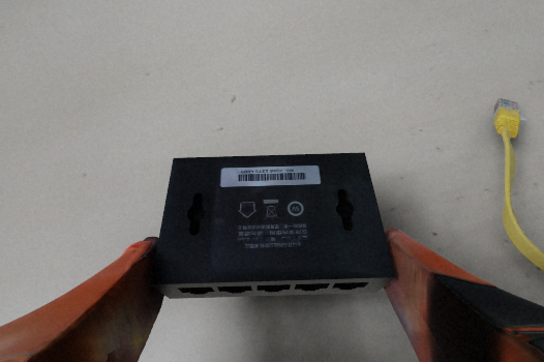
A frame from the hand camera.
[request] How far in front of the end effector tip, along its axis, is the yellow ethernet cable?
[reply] 8 centimeters
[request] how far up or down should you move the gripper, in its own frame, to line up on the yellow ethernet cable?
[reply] Up 4 centimeters
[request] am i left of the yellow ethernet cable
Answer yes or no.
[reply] Yes
